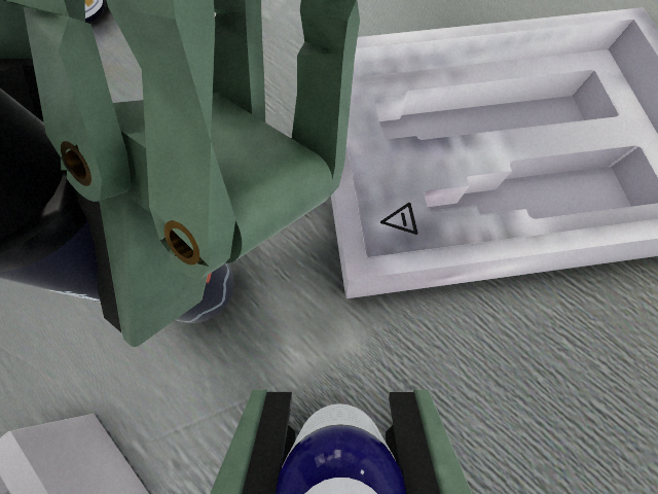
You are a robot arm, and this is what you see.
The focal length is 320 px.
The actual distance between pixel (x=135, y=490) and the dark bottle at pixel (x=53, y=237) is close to 125 millimeters.
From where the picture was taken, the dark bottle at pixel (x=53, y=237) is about 60 millimeters away.
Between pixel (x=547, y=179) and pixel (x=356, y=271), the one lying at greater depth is pixel (x=547, y=179).
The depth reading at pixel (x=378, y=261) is 125 millimeters.
